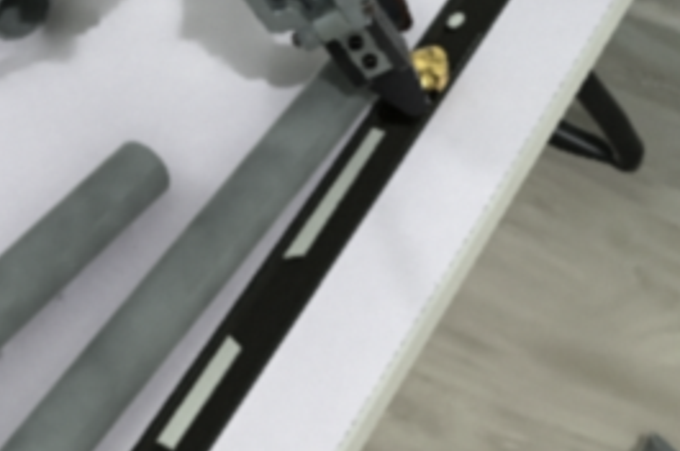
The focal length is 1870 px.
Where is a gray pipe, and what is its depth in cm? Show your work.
Location: (47, 431)
Edges: (107, 318), (161, 363)
Apparent span = sqrt((161 - 107)^2 + (363 - 318)^2) = 70 px
Real span: about 2.2 cm
Distance = focal length * real span / apparent span = 1870 * 2.2 / 70 = 58.8 cm
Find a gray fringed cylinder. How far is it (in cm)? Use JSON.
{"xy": [14, 290], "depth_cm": 57.6}
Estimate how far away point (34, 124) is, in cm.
66.8
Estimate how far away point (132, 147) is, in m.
0.628
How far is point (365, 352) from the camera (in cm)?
59.1
